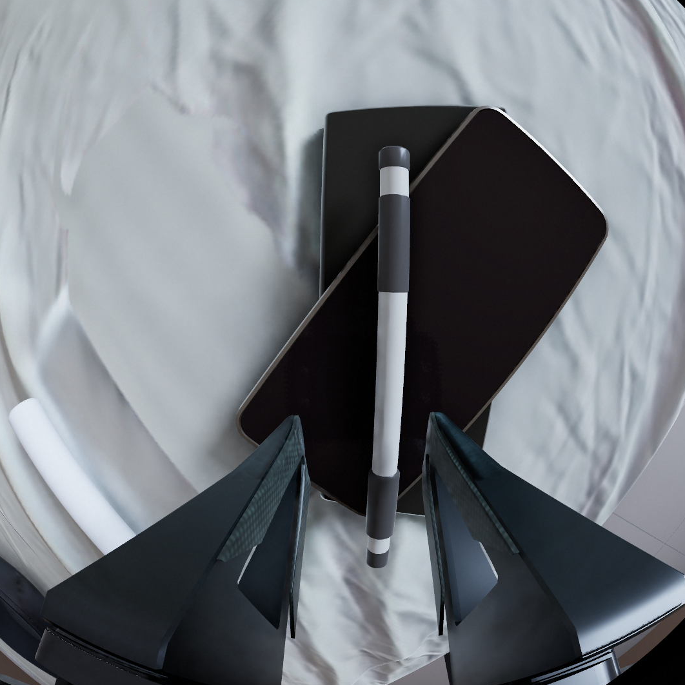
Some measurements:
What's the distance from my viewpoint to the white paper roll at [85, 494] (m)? Approximately 0.146 meters.
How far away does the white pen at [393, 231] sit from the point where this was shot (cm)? Approximately 9.9 centimeters.
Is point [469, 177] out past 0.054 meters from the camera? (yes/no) Yes.
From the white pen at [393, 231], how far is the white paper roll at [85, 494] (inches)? Approximately 8.2 inches.
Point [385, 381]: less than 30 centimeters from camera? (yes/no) Yes.
